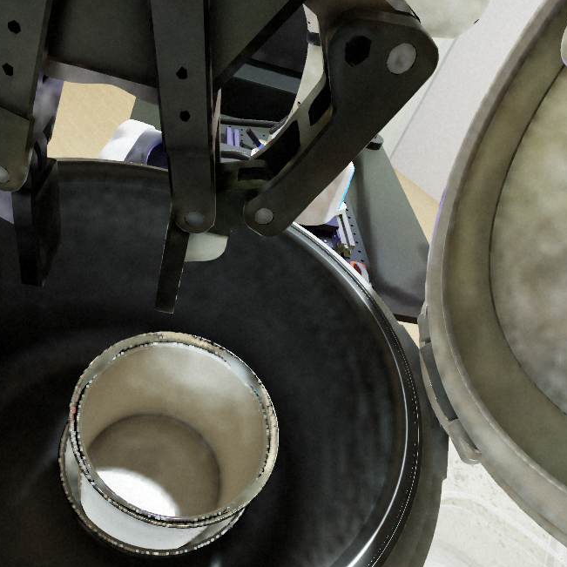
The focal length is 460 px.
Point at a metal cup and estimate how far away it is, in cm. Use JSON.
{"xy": [202, 427], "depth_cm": 30.9}
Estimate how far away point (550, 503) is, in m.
0.138
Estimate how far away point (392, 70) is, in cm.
9.9
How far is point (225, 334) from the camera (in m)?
0.327
